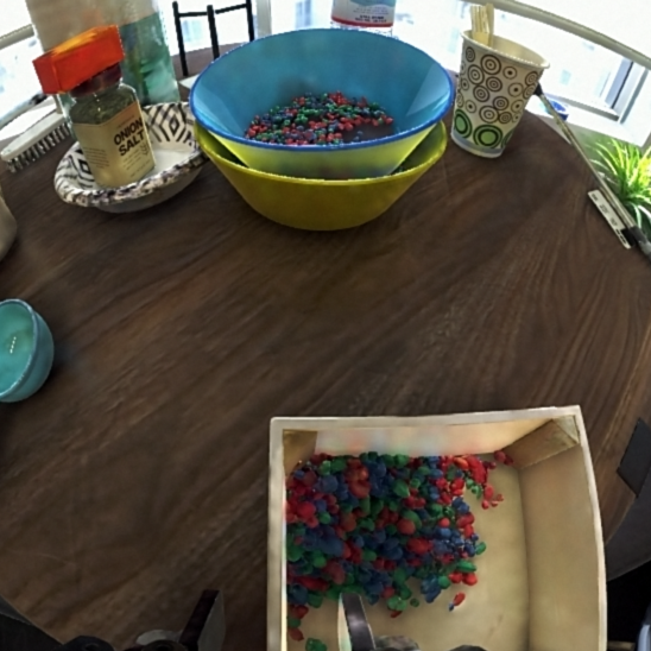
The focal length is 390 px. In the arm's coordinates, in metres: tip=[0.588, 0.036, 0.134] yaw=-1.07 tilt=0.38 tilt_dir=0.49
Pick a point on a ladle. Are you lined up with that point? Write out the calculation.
Ladle: at (643, 244)
Where the gripper would land: (284, 598)
Gap right in the picture ≈ 0.344 m
Gap up in the picture ≈ 0.246 m
Picture right, in the arm's axes = (cos(yaw), sin(yaw)) = (cos(-1.07), sin(-1.07)) = (0.480, -0.877)
Picture up, in the arm's axes = (-sin(yaw), cos(yaw)) = (0.877, 0.480)
Move = gap right × picture right + gap up × picture up = 0.344 × (0.480, -0.877) + 0.246 × (0.877, 0.480) = (0.381, -0.184) m
Goal = tip + move = (0.588, 0.036) + (0.381, -0.184) = (0.969, -0.148) m
Distance to move = √(0.381² + (-0.184)²) = 0.423 m
Lined up (within 0.02 m)? 0.423 ≥ 0.02, so no
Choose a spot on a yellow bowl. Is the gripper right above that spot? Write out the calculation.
Yellow bowl: at (335, 208)
Where the gripper would land: (284, 598)
Gap right in the picture ≈ 0.027 m
Gap up in the picture ≈ 0.205 m
Picture right, in the arm's axes = (cos(yaw), sin(yaw)) = (cos(-1.07), sin(-1.07)) = (0.480, -0.877)
Picture up, in the arm's axes = (-sin(yaw), cos(yaw)) = (0.877, 0.480)
Move = gap right × picture right + gap up × picture up = 0.027 × (0.480, -0.877) + 0.205 × (0.877, 0.480) = (0.193, 0.075) m
Goal = tip + move = (0.588, 0.036) + (0.193, 0.075) = (0.781, 0.111) m
Distance to move = √(0.193² + 0.075²) = 0.207 m
Lined up (within 0.02 m)? 0.207 ≥ 0.02, so no
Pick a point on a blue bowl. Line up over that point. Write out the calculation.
Blue bowl: at (359, 61)
Where the gripper would land: (284, 598)
Gap right in the picture ≈ 0.054 m
Gap up in the picture ≈ 0.355 m
Picture right, in the arm's axes = (cos(yaw), sin(yaw)) = (cos(-1.07), sin(-1.07)) = (0.480, -0.877)
Picture up, in the arm's axes = (-sin(yaw), cos(yaw)) = (0.877, 0.480)
Move = gap right × picture right + gap up × picture up = 0.054 × (0.480, -0.877) + 0.355 × (0.877, 0.480) = (0.337, 0.123) m
Goal = tip + move = (0.588, 0.036) + (0.337, 0.123) = (0.925, 0.159) m
Distance to move = √(0.337² + 0.123²) = 0.359 m
Already lined up (within 0.02 m)? 0.359 ≥ 0.02, so no
